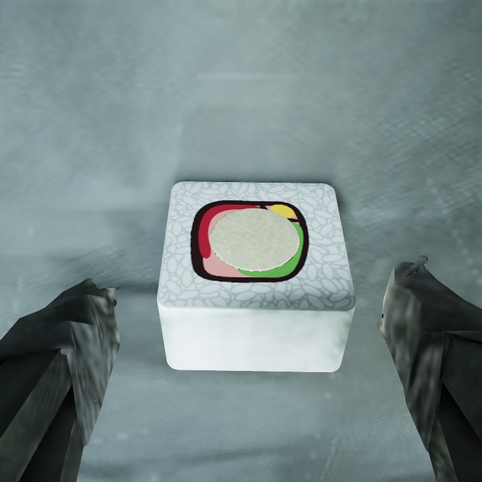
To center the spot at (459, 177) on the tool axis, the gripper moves 4.8 centimetres to the right and 1.7 centimetres up.
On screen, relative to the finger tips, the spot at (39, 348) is lower.
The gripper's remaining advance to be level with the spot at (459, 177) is 1.9 centimetres.
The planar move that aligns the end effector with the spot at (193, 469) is 2.3 centimetres to the left and 14.4 centimetres down.
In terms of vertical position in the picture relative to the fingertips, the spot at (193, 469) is further down.
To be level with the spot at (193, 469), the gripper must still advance 6.2 centimetres.
